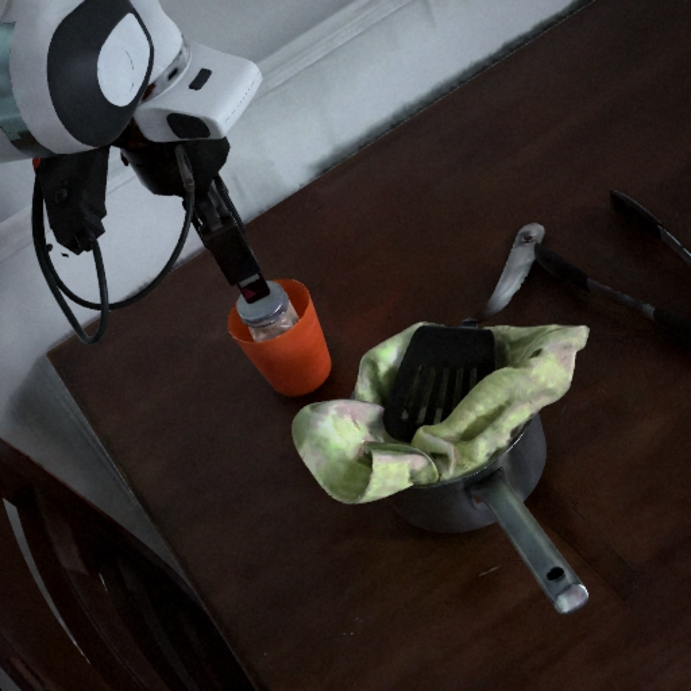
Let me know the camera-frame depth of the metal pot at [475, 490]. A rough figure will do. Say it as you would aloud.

One hundred centimetres

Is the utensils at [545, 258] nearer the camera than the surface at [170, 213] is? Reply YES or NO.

YES

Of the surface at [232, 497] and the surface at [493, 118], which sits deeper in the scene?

The surface at [493, 118]

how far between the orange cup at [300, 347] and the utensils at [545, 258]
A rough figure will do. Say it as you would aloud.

Twenty-three centimetres

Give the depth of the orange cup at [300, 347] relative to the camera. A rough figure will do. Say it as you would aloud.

One hundred nineteen centimetres

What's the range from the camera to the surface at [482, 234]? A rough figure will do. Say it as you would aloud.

One hundred thirty centimetres

